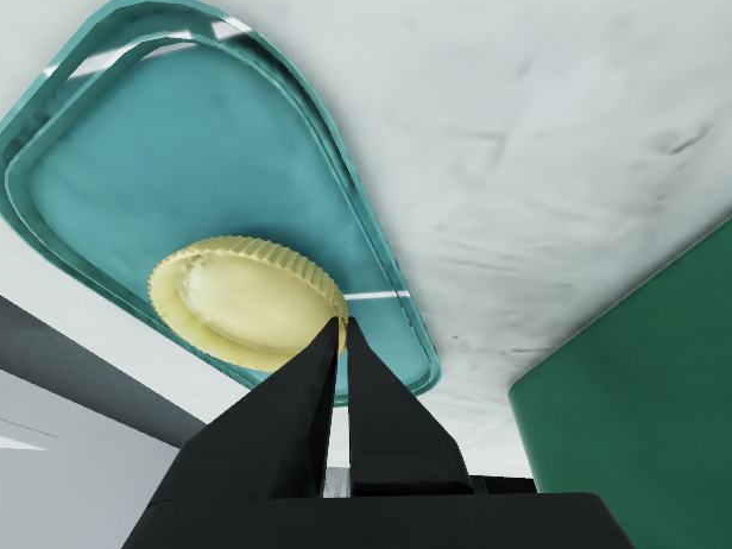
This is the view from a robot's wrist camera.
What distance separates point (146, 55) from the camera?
Approx. 6.9 centimeters.

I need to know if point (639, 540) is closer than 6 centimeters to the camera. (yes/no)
No.

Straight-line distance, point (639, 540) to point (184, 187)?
Approx. 24.1 centimeters.

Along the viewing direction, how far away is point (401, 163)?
Approx. 8.8 centimeters.

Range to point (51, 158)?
Approx. 9.1 centimeters.

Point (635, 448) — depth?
Approx. 10.4 centimeters.

